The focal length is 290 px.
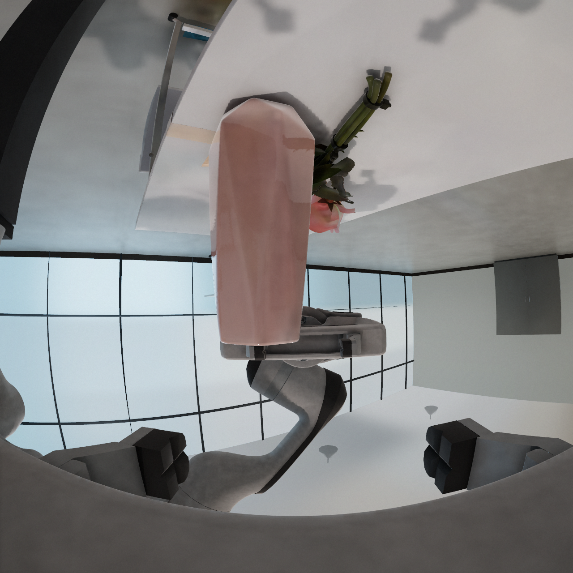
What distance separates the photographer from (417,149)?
0.922ft

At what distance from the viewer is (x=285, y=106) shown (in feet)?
0.677

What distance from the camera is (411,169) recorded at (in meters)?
0.332

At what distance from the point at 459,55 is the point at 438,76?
0.029m

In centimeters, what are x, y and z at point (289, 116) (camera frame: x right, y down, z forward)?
(0.2, -13.4, 19.9)

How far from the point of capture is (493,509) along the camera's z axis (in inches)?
0.90

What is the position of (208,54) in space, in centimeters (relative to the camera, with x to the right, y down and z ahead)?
(-5.4, -16.1, 14.8)

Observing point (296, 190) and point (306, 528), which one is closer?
point (306, 528)

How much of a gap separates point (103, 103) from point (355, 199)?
1274 mm

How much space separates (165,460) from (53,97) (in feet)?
4.984

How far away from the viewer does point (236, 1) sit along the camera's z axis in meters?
0.105

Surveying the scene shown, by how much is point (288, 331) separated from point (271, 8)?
0.213 metres

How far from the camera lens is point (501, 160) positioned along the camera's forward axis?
27.1cm

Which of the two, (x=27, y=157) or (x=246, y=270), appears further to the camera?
(x=27, y=157)

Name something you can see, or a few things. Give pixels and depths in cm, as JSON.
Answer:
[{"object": "rose", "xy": [323, 207], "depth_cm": 37.8}, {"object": "pink vase", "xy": [271, 250], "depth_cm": 18.9}]

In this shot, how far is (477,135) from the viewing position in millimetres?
231

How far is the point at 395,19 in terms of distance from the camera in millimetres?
114

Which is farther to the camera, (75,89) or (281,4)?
(75,89)
